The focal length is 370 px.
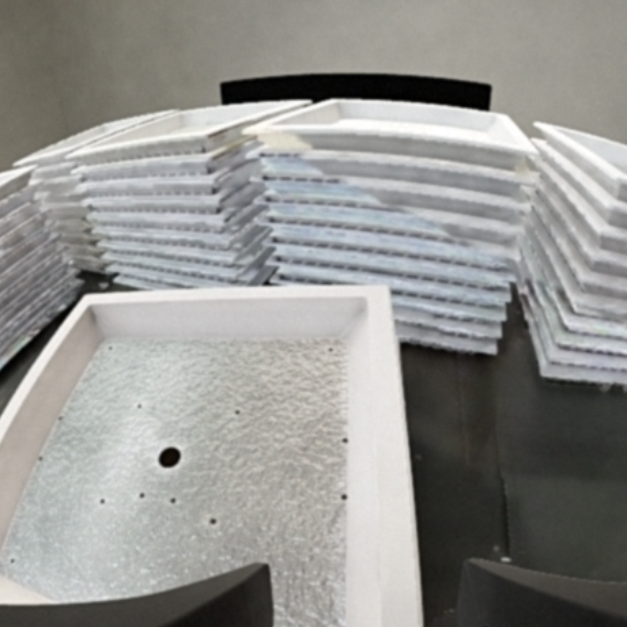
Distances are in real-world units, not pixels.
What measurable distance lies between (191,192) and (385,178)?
0.554 feet

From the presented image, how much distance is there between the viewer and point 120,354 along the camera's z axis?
8.08 inches

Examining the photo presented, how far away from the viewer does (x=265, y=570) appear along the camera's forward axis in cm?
5.4

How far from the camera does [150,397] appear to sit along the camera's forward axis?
177 mm

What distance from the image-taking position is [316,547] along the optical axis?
0.377 feet

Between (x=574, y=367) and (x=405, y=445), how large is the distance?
23.3 cm

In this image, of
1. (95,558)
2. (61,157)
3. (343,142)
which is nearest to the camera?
(95,558)

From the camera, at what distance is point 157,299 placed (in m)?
0.210

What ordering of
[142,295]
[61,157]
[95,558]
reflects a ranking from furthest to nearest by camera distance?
1. [61,157]
2. [142,295]
3. [95,558]

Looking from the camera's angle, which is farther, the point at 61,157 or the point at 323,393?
the point at 61,157

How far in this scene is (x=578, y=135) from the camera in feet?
0.950

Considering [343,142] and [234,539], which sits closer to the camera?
[234,539]

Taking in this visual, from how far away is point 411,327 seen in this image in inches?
12.55

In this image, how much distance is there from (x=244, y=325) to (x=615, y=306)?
25.6 cm

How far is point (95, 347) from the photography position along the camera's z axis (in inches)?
8.28

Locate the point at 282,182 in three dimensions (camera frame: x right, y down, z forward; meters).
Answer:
(-0.025, -0.098, 0.270)

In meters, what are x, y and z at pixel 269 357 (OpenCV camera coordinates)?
(-0.023, 0.023, 0.195)

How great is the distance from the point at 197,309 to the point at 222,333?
20 millimetres

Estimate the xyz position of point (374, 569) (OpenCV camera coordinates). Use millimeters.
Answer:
(17, 78, 94)

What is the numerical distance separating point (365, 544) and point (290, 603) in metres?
0.034

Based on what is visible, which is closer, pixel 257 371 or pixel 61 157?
pixel 257 371

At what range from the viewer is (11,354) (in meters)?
0.358

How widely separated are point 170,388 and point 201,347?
0.032 m
